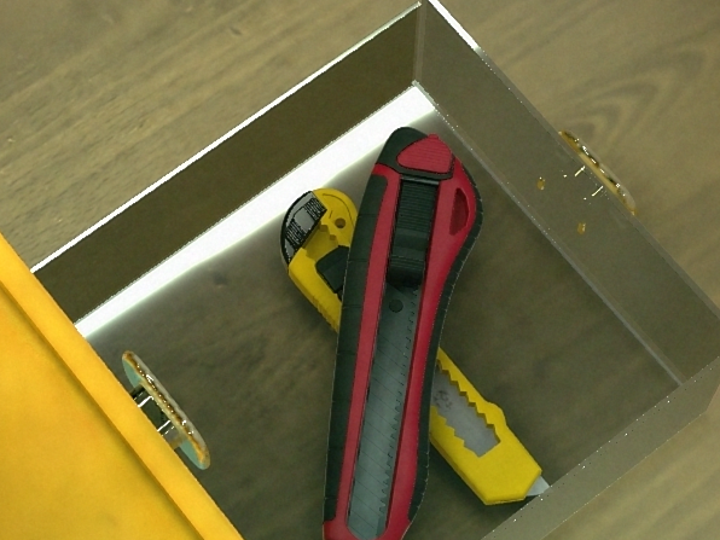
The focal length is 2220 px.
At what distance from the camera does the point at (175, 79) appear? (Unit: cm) Its depth is about 80.7 cm.
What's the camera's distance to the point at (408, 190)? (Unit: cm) Somewhere near 74.3 cm.
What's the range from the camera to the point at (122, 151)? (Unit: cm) Somewhere near 79.6 cm.
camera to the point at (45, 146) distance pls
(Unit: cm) 79.6 cm or so.
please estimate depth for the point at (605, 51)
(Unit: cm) Approximately 81.4 cm.
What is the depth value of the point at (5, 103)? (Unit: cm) I'd say 80.2 cm.
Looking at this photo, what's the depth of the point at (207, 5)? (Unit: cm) I'd estimate 81.9 cm.
